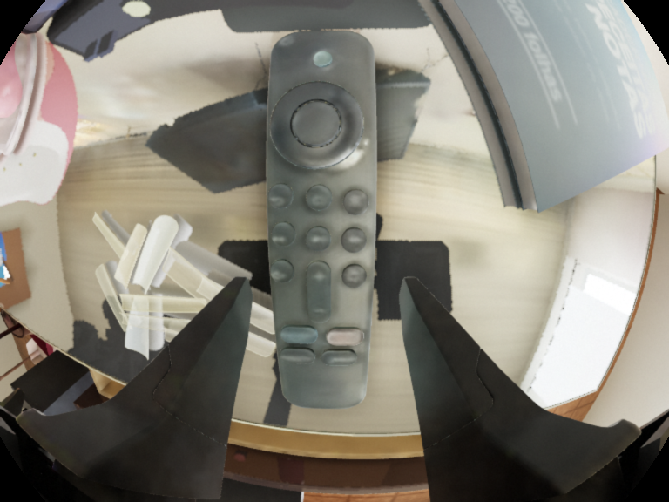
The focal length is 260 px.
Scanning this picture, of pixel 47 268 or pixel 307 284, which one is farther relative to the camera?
pixel 47 268

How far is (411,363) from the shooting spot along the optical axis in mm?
74

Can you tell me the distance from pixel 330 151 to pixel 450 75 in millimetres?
67

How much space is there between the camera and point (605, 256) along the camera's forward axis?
10.2cm

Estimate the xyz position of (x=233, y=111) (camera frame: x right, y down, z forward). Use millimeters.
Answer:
(-41, -56, 90)

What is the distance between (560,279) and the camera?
0.105 meters

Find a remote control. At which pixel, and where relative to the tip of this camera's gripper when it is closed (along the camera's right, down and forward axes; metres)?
(314, 344), offset (-0.004, 0.021, 0.002)

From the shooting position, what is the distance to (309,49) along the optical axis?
6.8cm

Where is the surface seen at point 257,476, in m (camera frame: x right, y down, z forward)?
(-0.077, 0.225, 0.188)

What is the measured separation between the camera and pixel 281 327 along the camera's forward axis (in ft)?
0.289

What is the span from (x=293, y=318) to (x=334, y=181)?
0.047m

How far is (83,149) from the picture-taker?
0.091 metres

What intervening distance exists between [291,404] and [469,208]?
127 mm

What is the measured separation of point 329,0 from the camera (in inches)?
3.08

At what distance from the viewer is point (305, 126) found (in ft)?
0.240

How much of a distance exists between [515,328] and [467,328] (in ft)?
0.103

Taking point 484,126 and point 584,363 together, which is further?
point 584,363

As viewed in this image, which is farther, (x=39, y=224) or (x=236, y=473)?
(x=236, y=473)
